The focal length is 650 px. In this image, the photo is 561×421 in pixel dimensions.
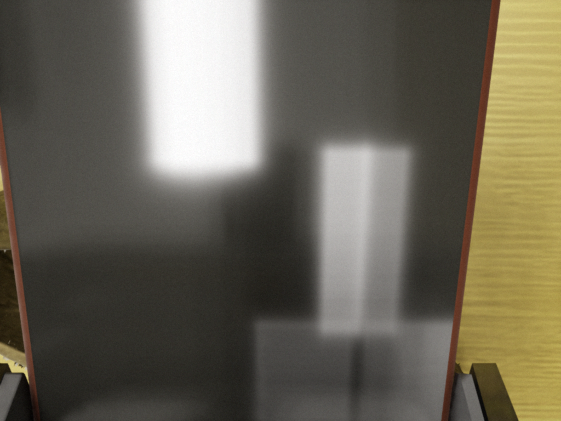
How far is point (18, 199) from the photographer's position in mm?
99

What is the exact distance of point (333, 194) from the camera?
9.9cm

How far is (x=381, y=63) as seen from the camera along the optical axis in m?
0.092

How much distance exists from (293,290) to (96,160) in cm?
3.7

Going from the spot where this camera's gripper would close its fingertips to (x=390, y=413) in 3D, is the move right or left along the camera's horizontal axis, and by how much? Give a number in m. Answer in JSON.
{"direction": "right", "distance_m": 0.026}

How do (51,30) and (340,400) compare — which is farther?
(340,400)

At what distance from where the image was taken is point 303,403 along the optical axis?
0.112 m

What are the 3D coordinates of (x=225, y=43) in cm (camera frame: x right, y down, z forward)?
(-0.8, -2.4, 9.2)

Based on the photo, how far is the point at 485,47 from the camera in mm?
92

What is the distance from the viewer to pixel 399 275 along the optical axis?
104 mm

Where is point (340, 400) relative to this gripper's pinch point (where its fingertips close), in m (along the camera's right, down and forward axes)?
(0.017, 0.000, -0.004)

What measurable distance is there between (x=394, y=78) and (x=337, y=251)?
2.8 cm

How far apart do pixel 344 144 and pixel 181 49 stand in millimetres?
27

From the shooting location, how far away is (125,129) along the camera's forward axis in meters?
0.096

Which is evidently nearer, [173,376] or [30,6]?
[30,6]

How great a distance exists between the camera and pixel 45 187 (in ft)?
0.324

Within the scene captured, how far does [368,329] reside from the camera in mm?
107

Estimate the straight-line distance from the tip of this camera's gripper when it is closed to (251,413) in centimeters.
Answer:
0.4

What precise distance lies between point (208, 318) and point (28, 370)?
3.3 centimetres

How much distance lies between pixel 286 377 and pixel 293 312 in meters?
0.013

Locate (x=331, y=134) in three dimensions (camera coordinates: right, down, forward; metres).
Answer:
(0.008, -0.011, 0.096)

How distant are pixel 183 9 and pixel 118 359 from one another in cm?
5.8

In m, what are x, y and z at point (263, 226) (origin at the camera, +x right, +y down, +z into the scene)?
(-0.003, 0.002, 0.101)
